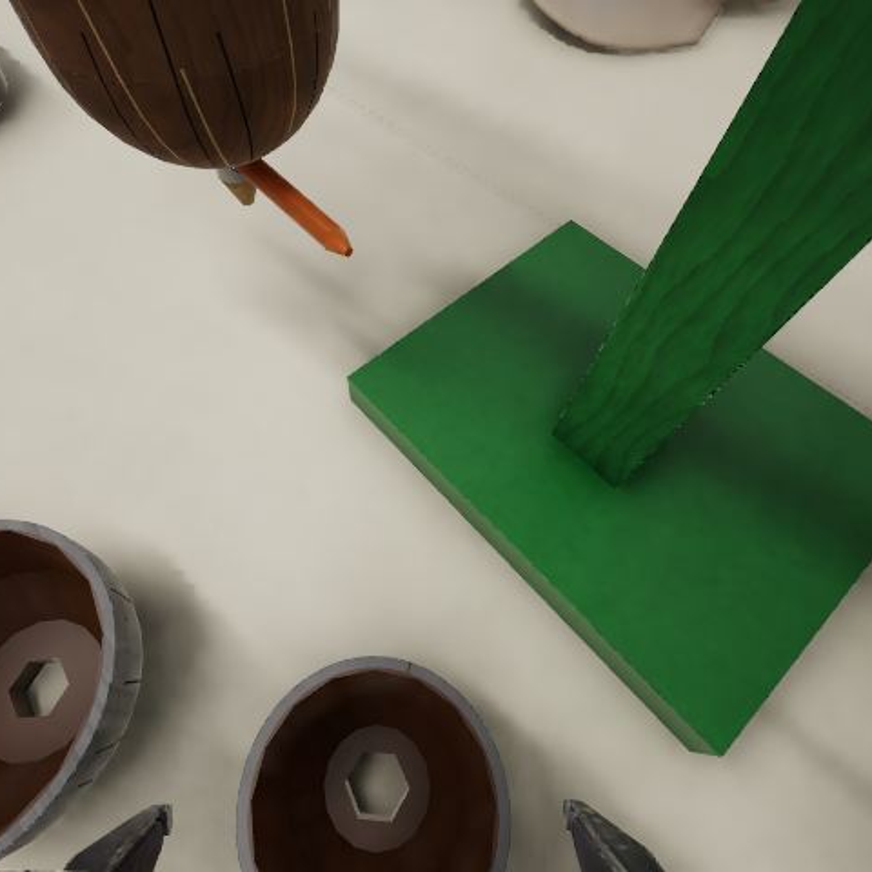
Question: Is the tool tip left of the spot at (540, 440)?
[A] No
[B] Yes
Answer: B

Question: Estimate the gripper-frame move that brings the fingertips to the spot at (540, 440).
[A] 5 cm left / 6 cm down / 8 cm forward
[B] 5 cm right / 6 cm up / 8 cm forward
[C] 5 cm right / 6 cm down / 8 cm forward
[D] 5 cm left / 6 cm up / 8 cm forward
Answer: B

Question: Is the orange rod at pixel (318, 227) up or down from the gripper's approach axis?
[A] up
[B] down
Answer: A

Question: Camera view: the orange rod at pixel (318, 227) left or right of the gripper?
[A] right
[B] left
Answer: B

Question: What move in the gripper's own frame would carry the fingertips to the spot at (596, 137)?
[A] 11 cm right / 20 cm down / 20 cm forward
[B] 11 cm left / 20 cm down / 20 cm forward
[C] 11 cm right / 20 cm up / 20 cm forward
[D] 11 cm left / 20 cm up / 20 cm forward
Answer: C

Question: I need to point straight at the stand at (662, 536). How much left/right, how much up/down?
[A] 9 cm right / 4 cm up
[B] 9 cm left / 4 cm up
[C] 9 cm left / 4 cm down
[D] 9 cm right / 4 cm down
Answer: A

